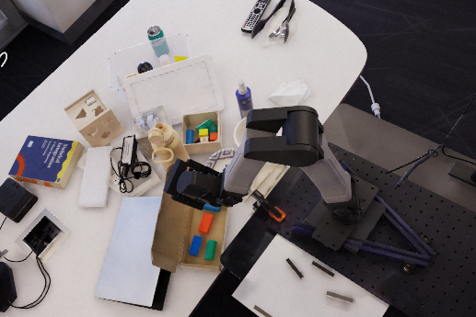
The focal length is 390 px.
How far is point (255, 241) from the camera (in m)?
1.032
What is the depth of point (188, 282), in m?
1.177
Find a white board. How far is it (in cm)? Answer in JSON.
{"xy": [290, 298], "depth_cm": 94.3}
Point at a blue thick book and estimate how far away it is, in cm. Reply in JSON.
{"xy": [49, 152], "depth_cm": 147.1}
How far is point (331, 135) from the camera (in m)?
1.114
